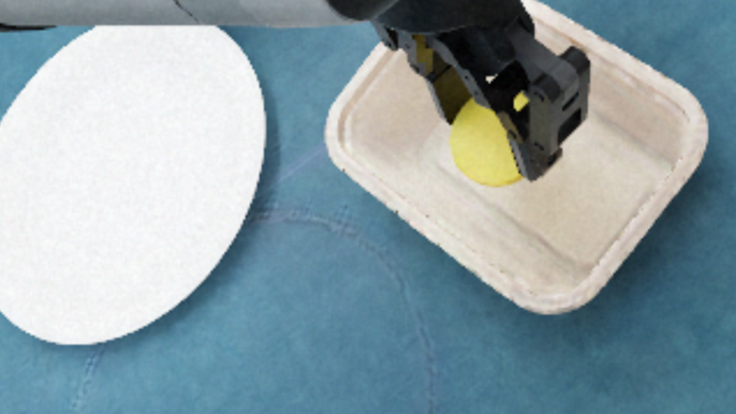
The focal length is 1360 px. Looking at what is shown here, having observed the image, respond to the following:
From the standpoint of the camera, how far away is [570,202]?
0.68m

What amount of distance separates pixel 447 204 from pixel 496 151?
57 mm

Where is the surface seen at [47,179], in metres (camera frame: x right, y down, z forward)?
(-0.198, -0.018, 0.859)

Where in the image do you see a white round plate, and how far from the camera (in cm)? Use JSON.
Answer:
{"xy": [140, 220], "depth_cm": 81.2}

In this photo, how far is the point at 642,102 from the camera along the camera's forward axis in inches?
25.13

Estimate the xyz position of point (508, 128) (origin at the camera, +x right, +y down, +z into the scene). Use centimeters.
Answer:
(6.2, -3.5, 59.4)

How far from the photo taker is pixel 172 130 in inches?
32.43

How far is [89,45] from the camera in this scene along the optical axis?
0.86 metres

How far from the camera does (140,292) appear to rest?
78.9 centimetres

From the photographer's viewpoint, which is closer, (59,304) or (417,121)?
(417,121)

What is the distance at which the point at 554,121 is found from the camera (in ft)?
1.81

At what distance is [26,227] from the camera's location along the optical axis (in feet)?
2.79

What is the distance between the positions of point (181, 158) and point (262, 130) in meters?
0.07

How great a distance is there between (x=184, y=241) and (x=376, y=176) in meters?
0.16

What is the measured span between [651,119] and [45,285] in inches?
15.06

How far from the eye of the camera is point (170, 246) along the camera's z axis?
0.80 metres

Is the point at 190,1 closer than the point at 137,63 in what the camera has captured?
Yes
